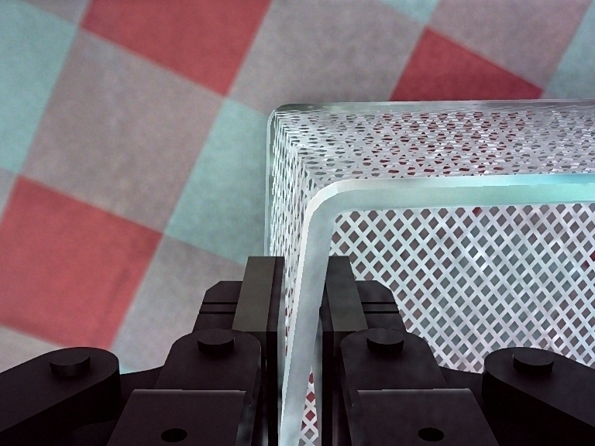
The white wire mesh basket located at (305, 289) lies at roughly 4.7 in from the camera.
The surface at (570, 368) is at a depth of 3.9 in.
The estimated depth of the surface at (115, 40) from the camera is 7.8 in.
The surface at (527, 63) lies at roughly 8.7 in from the camera.
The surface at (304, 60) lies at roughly 8.2 in from the camera.
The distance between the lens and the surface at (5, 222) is 8.1 in.
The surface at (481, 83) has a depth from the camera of 8.7 in.
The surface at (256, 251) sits 8.7 in from the camera.
